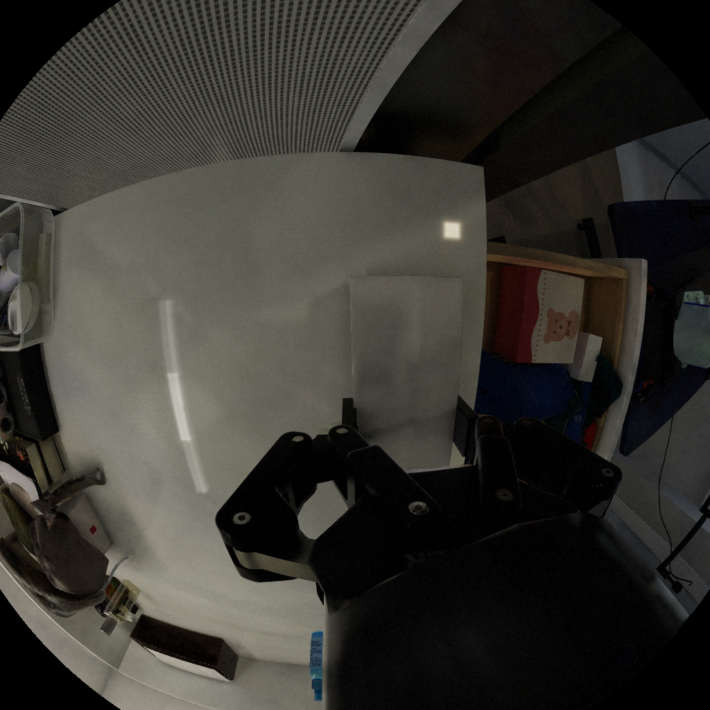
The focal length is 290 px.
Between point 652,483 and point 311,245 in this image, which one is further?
point 652,483

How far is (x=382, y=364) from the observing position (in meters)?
0.142

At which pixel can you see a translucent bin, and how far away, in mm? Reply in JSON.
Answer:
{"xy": [32, 295], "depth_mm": 153}

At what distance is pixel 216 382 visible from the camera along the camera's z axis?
0.209 meters

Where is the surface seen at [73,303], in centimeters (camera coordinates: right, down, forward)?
(-26.9, -4.9, 18.5)

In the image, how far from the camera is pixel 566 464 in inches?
3.48

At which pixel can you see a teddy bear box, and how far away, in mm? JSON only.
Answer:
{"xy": [549, 301], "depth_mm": 334}

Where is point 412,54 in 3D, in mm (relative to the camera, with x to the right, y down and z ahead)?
(22, -118, 70)

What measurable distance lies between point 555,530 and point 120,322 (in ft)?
0.942

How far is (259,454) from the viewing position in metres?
0.225

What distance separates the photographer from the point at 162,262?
0.185 meters

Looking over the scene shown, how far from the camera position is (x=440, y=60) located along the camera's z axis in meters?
0.086

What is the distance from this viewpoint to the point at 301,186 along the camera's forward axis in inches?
7.01

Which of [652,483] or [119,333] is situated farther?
[652,483]

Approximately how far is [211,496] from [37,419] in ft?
0.763

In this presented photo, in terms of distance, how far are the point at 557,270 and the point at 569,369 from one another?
16.3cm

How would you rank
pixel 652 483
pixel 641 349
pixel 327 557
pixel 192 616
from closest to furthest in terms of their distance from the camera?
pixel 327 557
pixel 192 616
pixel 641 349
pixel 652 483

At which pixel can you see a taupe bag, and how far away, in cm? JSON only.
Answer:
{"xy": [90, 555], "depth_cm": 18.8}

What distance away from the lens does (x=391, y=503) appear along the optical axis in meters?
0.072

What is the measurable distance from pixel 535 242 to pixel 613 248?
60.5cm
